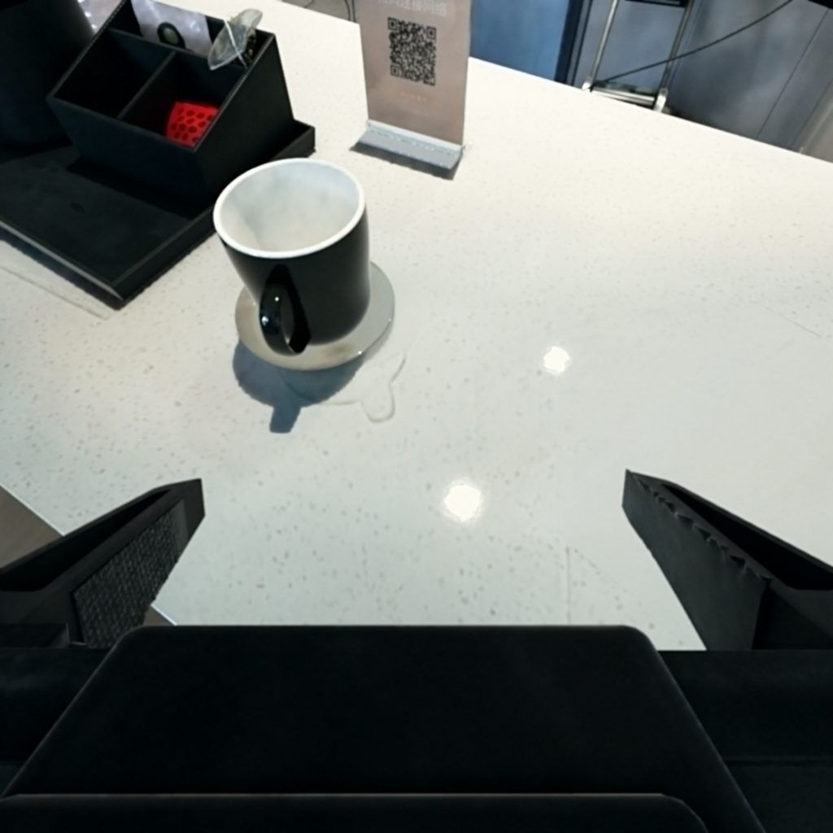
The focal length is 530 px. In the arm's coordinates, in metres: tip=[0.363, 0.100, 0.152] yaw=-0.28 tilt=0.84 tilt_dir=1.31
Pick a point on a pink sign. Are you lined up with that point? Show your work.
Pink sign: pixel (407, 96)
Where the gripper would land if lowered vertically: (419, 622)
Offset right in the image ≈ -0.008 m
Offset up in the image ≈ 0.429 m
Image right, in the arm's axes = (cos(yaw), sin(yaw)) = (cos(-0.28), sin(-0.28)) = (0.961, -0.276)
Image up, in the arm's axes = (-sin(yaw), cos(yaw)) = (0.276, 0.961)
Move = offset right · image right + offset up · image up = -0.008 · (0.961, -0.276) + 0.429 · (0.276, 0.961) = (0.111, 0.414) m
New position = tip + move = (0.363, 0.100) + (0.111, 0.414) = (0.474, 0.514) m
Distance to move = √(0.111² + 0.414²) = 0.429 m
Lined up (within 0.02 m)? 0.429 ≥ 0.02, so no
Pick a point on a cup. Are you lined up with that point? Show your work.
Cup: pixel (300, 279)
Where the gripper would land if lowered vertically: (419, 622)
Offset right in the image ≈ -0.065 m
Offset up in the image ≈ 0.170 m
Image right, in the arm's axes = (cos(yaw), sin(yaw)) = (cos(-0.28), sin(-0.28)) = (0.961, -0.276)
Image up, in the arm's axes = (-sin(yaw), cos(yaw)) = (0.276, 0.961)
Move = offset right · image right + offset up · image up = -0.065 · (0.961, -0.276) + 0.170 · (0.276, 0.961) = (-0.016, 0.181) m
New position = tip + move = (0.363, 0.100) + (-0.016, 0.181) = (0.347, 0.281) m
Distance to move = √((-0.016)² + 0.181²) = 0.182 m
Lined up (within 0.02 m)? 0.182 ≥ 0.02, so no
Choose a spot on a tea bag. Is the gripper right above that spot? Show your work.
Tea bag: pixel (226, 46)
Where the gripper would land if lowered vertically: (419, 622)
Offset right in the image ≈ -0.145 m
Offset up in the image ≈ 0.404 m
Image right, in the arm's axes = (cos(yaw), sin(yaw)) = (cos(-0.28), sin(-0.28)) = (0.961, -0.276)
Image up, in the arm's axes = (-sin(yaw), cos(yaw)) = (0.276, 0.961)
Move = offset right · image right + offset up · image up = -0.145 · (0.961, -0.276) + 0.404 · (0.276, 0.961) = (-0.028, 0.428) m
New position = tip + move = (0.363, 0.100) + (-0.028, 0.428) = (0.335, 0.528) m
Distance to move = √((-0.028)² + 0.428²) = 0.429 m
Lined up (within 0.02 m)? 0.429 ≥ 0.02, so no
